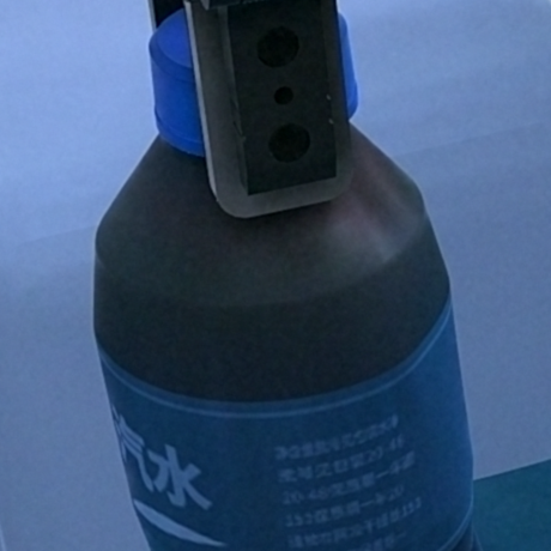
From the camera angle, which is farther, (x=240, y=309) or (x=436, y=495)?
(x=436, y=495)

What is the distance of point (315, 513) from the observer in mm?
396

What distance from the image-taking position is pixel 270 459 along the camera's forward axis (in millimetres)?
390

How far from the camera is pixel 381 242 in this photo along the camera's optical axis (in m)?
0.386

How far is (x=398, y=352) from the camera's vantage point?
38.8 cm

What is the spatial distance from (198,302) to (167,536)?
5.1 centimetres

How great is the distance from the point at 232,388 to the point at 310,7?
0.067 meters

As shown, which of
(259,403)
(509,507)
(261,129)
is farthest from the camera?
(509,507)

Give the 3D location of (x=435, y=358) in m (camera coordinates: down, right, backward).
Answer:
(0.014, 0.026, -0.400)

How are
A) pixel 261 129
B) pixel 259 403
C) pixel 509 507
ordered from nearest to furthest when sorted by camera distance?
pixel 261 129 < pixel 259 403 < pixel 509 507

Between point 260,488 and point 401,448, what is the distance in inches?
0.95

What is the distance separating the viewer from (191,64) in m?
0.376

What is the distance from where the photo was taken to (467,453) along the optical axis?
16.48 inches

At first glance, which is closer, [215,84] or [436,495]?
[215,84]

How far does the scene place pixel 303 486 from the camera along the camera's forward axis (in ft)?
1.290

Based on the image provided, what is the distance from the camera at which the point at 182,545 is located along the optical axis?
1.344 ft

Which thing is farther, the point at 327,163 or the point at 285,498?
the point at 285,498

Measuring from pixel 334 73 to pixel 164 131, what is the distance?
3.4cm

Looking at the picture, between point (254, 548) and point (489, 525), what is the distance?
178mm

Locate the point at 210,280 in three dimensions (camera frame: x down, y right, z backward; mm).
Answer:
(1, -10, -381)

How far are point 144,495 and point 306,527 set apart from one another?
3.2cm

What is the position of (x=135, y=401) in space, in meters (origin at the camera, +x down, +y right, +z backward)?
(0.021, -0.023, -0.399)

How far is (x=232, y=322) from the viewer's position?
0.380m
